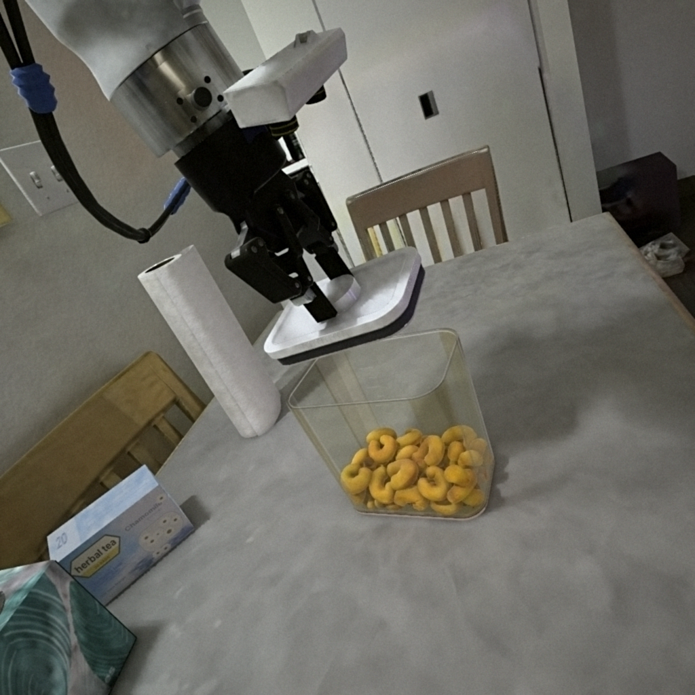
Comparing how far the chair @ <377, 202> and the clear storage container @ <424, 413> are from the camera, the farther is the chair.
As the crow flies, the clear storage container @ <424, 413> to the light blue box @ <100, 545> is 40 centimetres.
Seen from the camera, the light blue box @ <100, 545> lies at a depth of 51 centimetres.
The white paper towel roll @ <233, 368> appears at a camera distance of 65 centimetres.
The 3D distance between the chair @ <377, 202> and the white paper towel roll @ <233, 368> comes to 86 centimetres.
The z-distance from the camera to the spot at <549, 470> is 44 centimetres.
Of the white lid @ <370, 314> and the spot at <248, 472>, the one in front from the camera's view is the white lid @ <370, 314>.
